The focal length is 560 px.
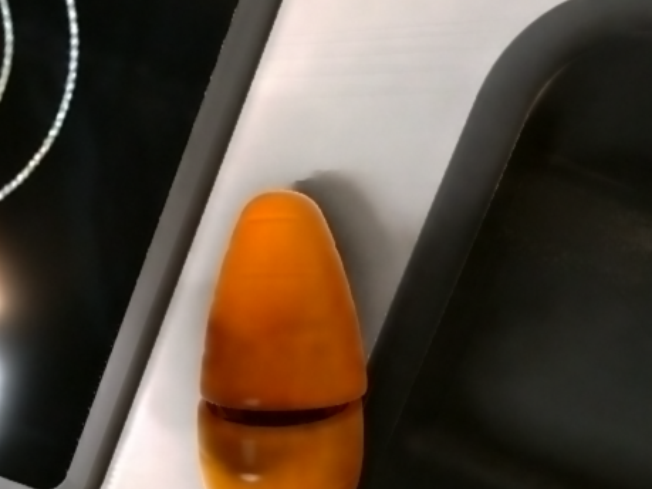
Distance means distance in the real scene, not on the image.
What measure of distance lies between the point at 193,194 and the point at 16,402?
6.8cm

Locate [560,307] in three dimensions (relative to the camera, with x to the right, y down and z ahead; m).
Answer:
(0.085, 0.023, 0.209)

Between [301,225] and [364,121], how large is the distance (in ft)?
0.118

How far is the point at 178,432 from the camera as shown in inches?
5.66

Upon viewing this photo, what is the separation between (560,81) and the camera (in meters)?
0.155

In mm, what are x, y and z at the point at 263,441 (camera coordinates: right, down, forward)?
(-12, 38, 107)

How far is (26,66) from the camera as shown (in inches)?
5.04

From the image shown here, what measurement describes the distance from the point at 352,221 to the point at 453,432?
11.2 centimetres

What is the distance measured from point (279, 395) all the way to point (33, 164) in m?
0.080

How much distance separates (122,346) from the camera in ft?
0.450

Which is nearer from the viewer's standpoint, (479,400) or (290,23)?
(290,23)

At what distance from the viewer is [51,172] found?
0.131m

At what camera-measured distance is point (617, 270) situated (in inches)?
8.19

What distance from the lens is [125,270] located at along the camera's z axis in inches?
5.28

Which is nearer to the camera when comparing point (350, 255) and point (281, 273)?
point (281, 273)

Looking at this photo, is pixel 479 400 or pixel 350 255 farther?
pixel 479 400

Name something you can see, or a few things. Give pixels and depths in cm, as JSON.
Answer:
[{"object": "carrot", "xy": [286, 346], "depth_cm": 10.8}]

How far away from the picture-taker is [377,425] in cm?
14.1
